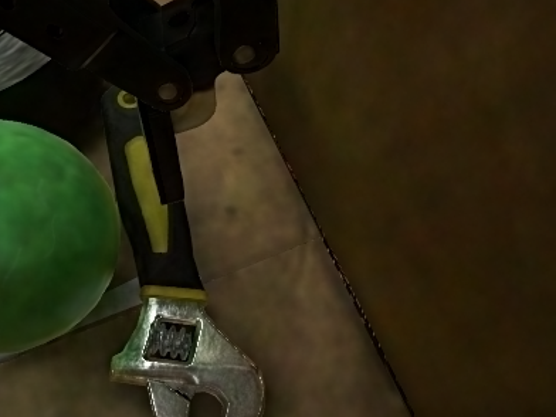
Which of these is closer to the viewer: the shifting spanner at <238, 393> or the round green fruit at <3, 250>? The round green fruit
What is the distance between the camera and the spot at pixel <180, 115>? ~14.4 cm
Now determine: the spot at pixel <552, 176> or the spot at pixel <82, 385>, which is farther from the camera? The spot at pixel <82, 385>
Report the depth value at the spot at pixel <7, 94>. ~21.8 cm
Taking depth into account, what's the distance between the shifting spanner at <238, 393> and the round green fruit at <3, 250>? ~9.8 cm
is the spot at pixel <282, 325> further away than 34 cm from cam No
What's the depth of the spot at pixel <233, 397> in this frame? ~21.1 cm
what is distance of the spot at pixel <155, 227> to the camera ~23.2 cm
